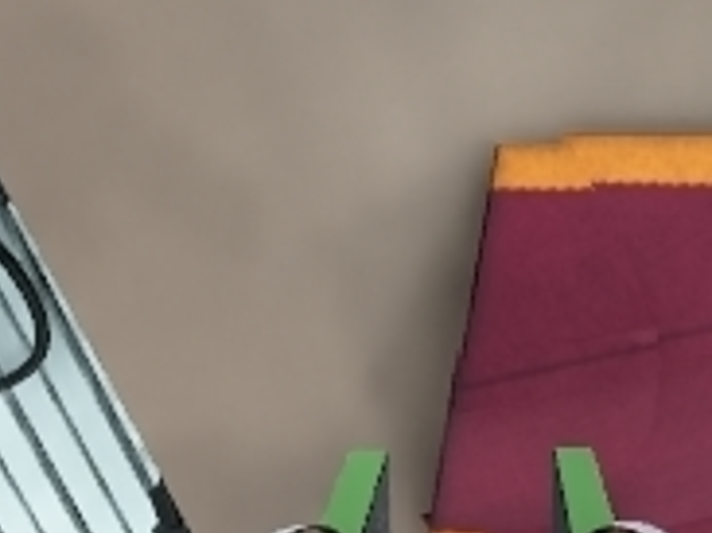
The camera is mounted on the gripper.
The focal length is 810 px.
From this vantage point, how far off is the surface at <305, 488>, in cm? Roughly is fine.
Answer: 27 cm
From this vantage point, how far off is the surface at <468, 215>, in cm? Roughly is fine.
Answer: 24 cm
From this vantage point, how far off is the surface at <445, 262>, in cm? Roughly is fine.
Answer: 24 cm
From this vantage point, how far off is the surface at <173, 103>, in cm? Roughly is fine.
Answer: 24 cm
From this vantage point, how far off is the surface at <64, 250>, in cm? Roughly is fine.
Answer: 26 cm
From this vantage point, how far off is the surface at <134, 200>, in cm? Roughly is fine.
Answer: 25 cm
